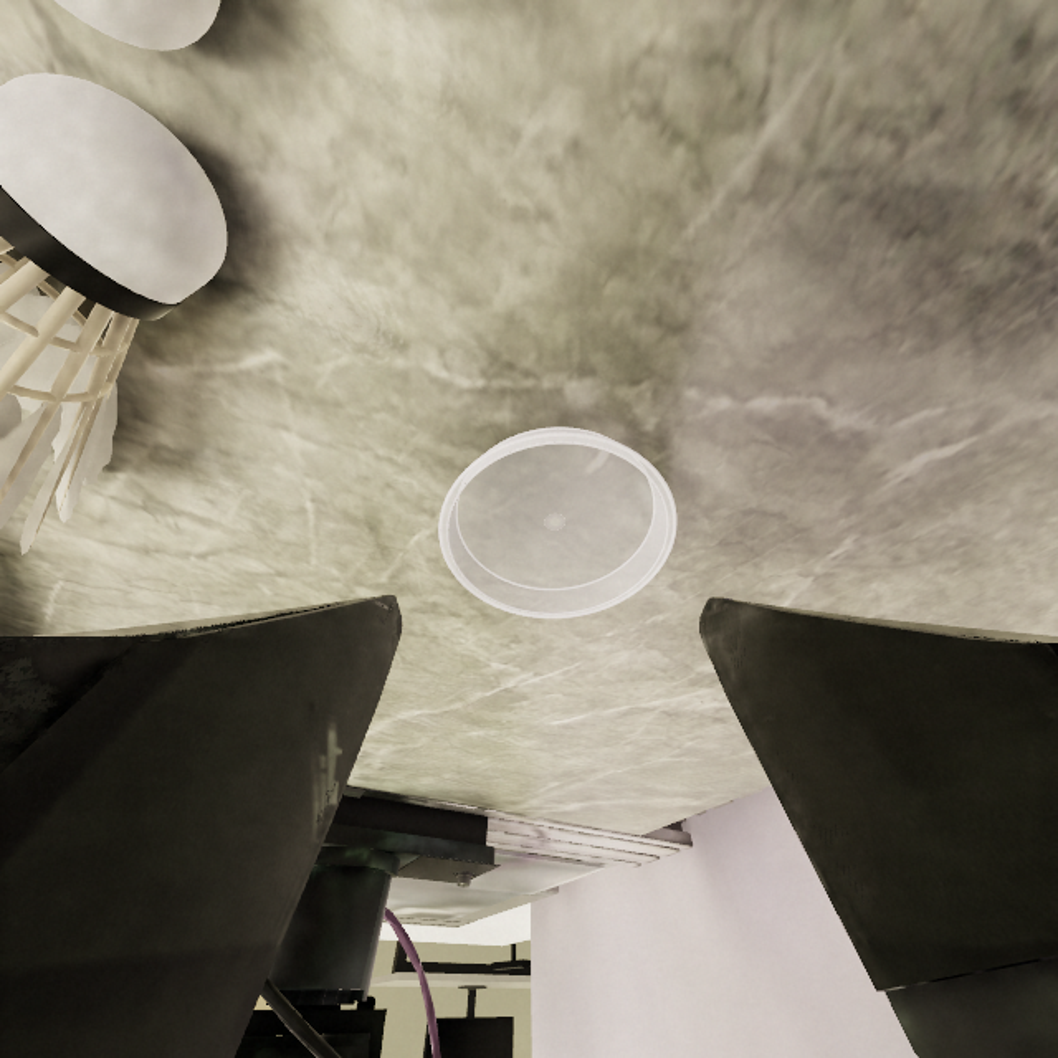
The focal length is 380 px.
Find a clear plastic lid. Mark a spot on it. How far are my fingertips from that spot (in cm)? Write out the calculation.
Where the fingertips would meet: pixel (552, 585), depth ≈ 9.9 cm
Clear plastic lid: pixel (551, 496), depth ≈ 11.2 cm
Ahead = object depth - fingertip depth = 11.2 - 9.9 = 1.3 cm
Right of the fingertips ≈ 0.1 cm
Down from the fingertips ≈ -2.4 cm
Straight-line distance = sqrt(ahead^2 + right^2 + down^2) = sqrt(1.3^2 + 0.1^2 + (-2.4)^2) = 2.7 cm
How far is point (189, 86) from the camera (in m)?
0.063
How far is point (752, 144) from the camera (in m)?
0.068
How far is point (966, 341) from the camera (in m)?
0.088
